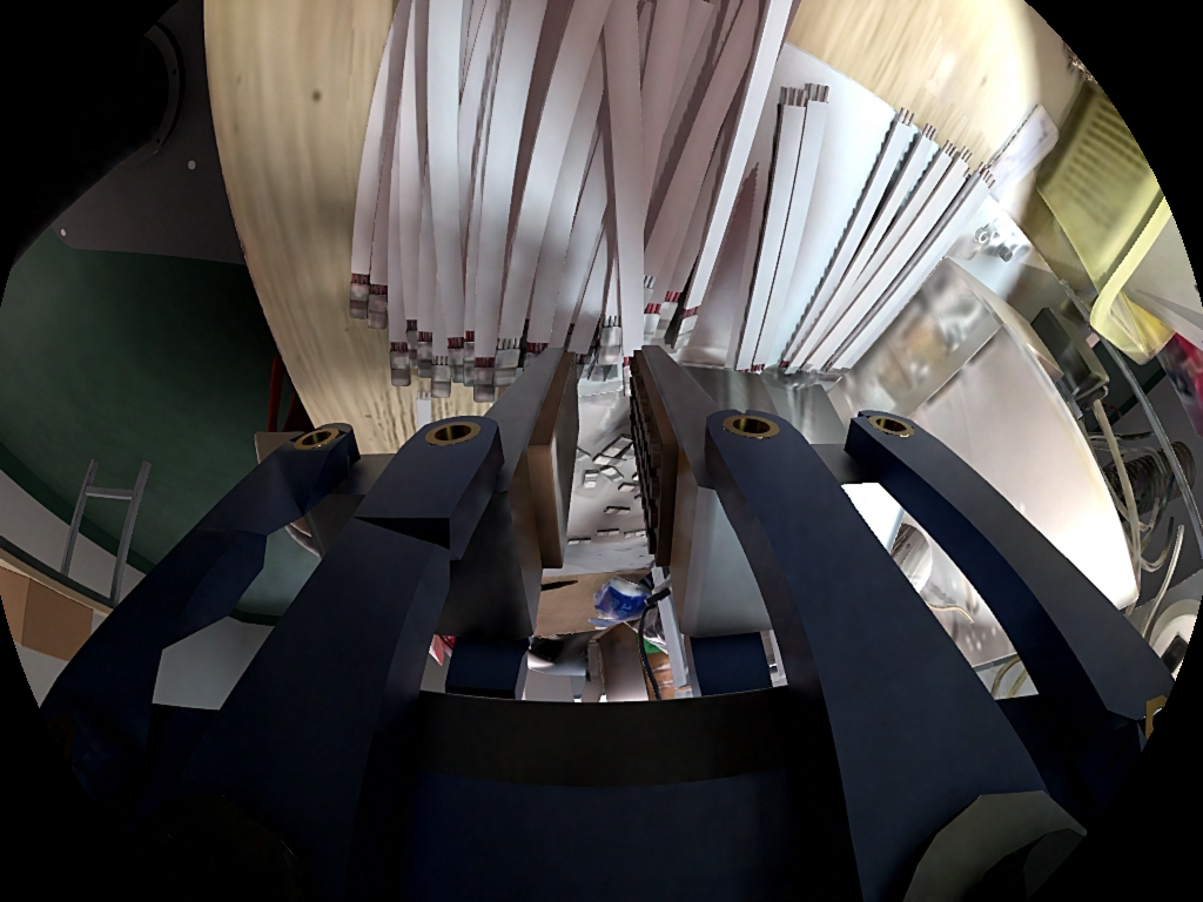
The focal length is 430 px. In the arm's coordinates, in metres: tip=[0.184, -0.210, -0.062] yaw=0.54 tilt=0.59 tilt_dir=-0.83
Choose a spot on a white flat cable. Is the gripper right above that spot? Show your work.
White flat cable: at (811, 136)
Where the gripper would land: (588, 316)
Error right in the image ≈ 0.060 m
Error up in the image ≈ 0.053 m
Image right, in the arm's axes = (cos(yaw), sin(yaw)) = (cos(0.54), sin(0.54)) = (0.858, 0.514)
Image up, in the arm's axes = (-sin(yaw), cos(yaw)) = (-0.514, 0.858)
Move = error right · image right + error up · image up = 0.060 · (0.858, 0.514) + 0.053 · (-0.514, 0.858) = (0.024, 0.076) m
Target = tip + move = (0.184, -0.210) + (0.024, 0.076) = (0.208, -0.134) m
Length of the move = √(0.024² + 0.076²) = 0.080 m
Lined up (within 0.02 m)? 0.080 ≥ 0.02, so no
